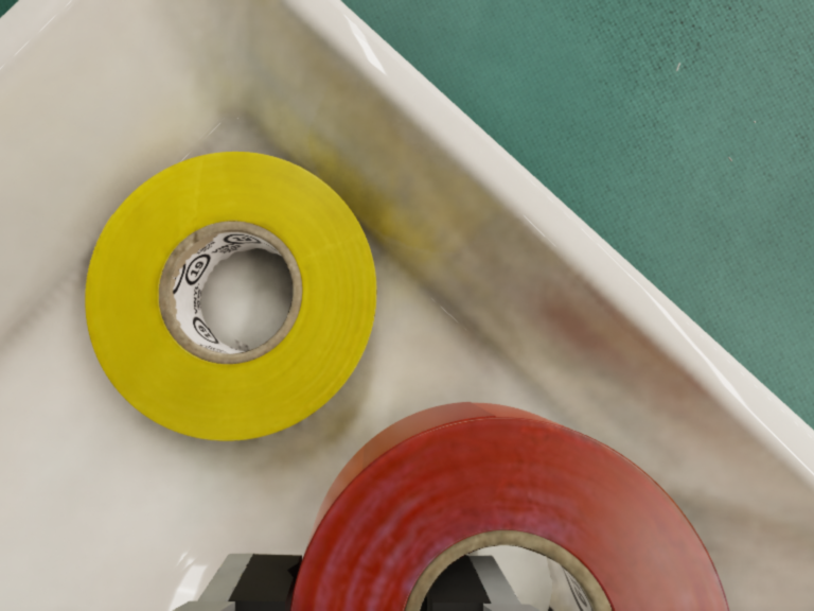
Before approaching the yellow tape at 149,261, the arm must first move 2 inches to the left and 3 inches up.
